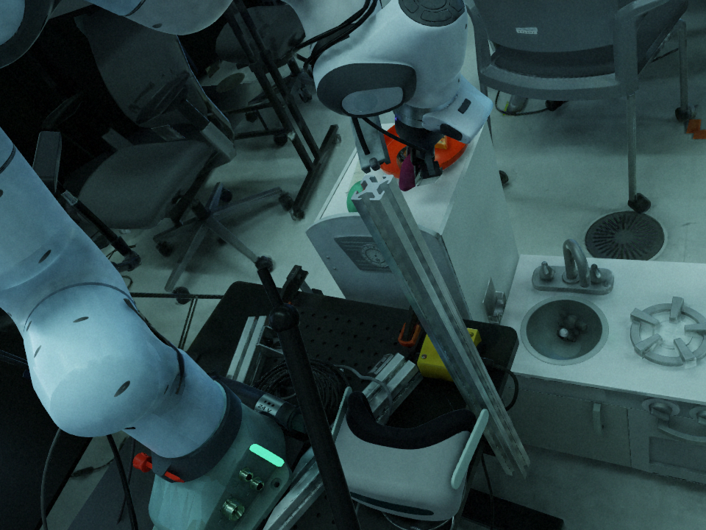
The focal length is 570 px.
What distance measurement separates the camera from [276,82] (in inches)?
90.70

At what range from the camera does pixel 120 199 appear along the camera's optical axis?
2.14 meters

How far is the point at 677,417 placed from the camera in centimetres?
103.5

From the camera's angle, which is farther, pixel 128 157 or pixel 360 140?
pixel 128 157

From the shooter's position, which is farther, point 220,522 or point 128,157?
point 128,157

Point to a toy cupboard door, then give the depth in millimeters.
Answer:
(602, 438), 1207 millimeters

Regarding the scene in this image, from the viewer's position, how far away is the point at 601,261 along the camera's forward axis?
120.4 centimetres

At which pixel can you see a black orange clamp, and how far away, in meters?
(412, 327), 0.903 meters

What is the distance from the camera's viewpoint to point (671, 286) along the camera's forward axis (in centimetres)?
110.9

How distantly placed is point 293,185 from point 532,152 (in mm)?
1058

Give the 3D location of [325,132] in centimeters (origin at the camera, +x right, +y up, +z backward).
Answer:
(-13.8, 65.9, -283.4)

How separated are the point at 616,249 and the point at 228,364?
50.16 inches

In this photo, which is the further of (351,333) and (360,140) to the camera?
(351,333)

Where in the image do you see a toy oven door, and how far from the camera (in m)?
[704, 448], 1.095 m

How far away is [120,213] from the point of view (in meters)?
2.08

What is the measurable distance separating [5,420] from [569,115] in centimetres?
209.8

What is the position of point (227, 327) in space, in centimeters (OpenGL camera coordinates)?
(-24.2, -12.1, -109.8)

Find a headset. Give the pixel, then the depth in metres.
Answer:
(412, 476), 0.625 metres

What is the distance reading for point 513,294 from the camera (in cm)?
123.2

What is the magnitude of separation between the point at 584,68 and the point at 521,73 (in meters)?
0.18

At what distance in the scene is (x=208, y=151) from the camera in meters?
2.19
